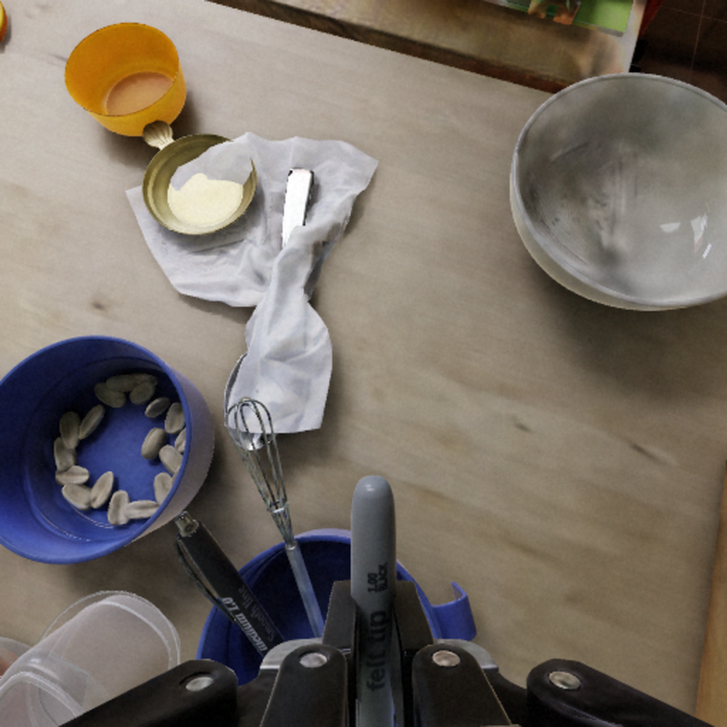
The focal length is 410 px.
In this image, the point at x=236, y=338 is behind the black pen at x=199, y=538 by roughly 9.6cm.
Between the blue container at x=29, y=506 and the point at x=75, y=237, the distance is 17.1cm.
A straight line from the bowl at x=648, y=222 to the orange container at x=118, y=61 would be 38.4cm long.
